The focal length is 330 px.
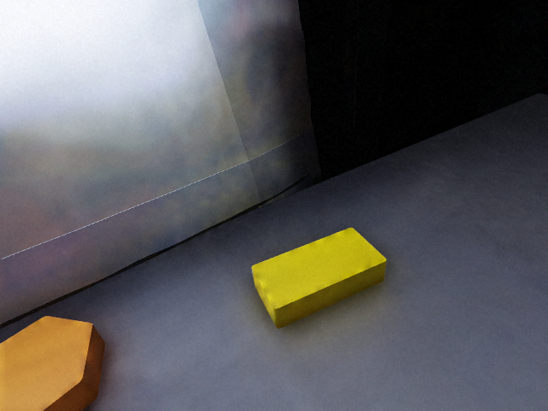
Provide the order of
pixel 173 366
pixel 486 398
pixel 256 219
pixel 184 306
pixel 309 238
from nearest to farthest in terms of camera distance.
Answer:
pixel 486 398
pixel 173 366
pixel 184 306
pixel 309 238
pixel 256 219

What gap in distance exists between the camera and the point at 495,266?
16.4 cm

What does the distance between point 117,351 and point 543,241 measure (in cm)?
22.2

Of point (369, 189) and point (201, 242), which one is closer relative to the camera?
point (201, 242)

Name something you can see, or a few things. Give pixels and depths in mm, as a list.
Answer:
- yellow block (342,268): 154 mm

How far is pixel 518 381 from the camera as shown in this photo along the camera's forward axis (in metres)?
0.120

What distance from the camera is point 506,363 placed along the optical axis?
0.125m

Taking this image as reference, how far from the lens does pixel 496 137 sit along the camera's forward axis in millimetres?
276

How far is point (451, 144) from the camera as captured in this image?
0.274 metres

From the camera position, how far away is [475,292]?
15.3 cm

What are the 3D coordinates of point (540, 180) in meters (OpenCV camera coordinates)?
(0.180, -0.017, 0.219)

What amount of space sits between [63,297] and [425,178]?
241mm

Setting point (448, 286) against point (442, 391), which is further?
point (448, 286)

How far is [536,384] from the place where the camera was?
0.388ft

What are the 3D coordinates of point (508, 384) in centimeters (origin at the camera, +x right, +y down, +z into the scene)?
(8.6, 6.6, 11.9)

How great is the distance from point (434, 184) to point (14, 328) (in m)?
0.263

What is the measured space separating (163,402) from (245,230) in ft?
0.344

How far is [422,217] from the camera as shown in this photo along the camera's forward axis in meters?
0.201
